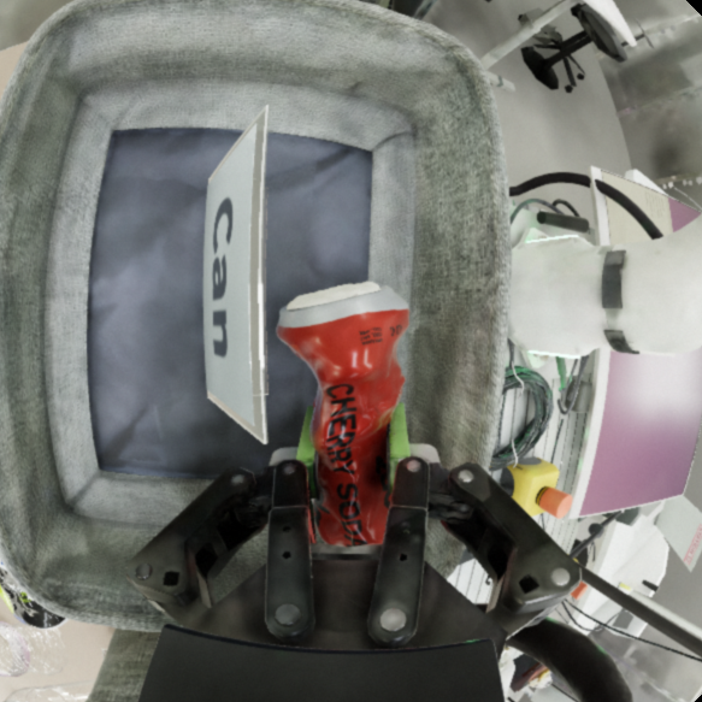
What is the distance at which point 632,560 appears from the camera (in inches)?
26.82

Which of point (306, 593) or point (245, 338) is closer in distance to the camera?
point (306, 593)

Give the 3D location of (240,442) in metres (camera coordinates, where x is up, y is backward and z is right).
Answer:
(-0.052, -0.182, -0.063)

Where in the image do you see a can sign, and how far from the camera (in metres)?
(241, 220), 0.116 metres

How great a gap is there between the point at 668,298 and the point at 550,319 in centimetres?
14.3

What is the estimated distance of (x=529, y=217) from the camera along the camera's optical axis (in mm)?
410

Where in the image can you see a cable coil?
[521,449]

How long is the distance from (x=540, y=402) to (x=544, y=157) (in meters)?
1.632

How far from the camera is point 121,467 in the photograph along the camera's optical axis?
0.521 ft

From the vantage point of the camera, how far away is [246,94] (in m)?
0.153

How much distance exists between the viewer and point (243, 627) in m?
0.065

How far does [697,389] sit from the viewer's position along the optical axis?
16.85 inches

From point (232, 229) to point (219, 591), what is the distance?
16.4cm

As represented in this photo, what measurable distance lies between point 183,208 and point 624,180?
667 millimetres

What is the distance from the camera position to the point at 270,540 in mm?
84

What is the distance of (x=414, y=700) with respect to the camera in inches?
1.01

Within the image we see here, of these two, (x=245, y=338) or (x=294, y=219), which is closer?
(x=245, y=338)

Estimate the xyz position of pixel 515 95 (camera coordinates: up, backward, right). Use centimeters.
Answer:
(134.0, -130.1, 87.9)

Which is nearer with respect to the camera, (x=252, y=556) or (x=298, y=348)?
(x=298, y=348)
